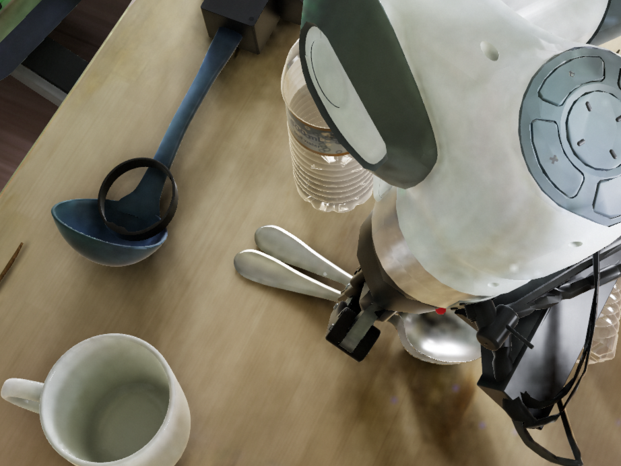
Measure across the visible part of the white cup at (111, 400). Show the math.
True span ≈ 8.2 cm
Edge pixels: (59, 454), (159, 352)
Apparent span = √((159 - 59)² + (454 - 352)²) = 143 px
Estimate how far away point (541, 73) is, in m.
0.396
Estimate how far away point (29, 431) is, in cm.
70.7
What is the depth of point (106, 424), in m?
0.699
